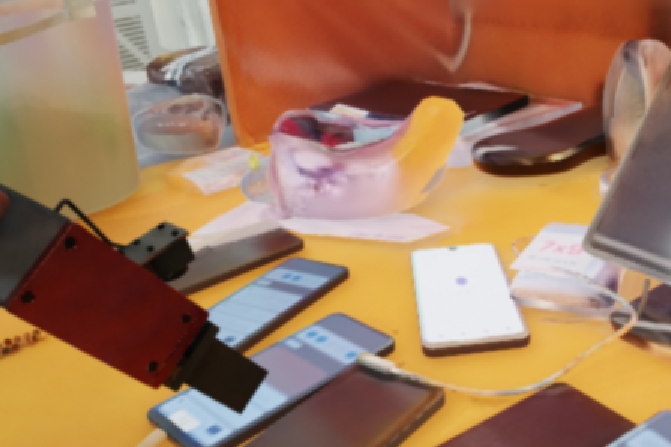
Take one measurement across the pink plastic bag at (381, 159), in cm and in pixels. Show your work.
True size ~ 19.5 cm
Opposite edges: (267, 170), (450, 153)
Size in pixels = sqrt((450 - 267)**2 + (170 - 153)**2) = 184 px
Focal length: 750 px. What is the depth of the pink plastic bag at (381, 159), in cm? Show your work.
Depth = focal length * true size / size in pixels = 750 * 19.5 / 184 = 79.5 cm
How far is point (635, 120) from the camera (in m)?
0.839
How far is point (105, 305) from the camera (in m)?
0.327
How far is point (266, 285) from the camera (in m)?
0.631
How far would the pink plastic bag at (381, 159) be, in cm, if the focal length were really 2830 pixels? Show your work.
Depth = focal length * true size / size in pixels = 2830 * 19.5 / 184 = 299.9 cm
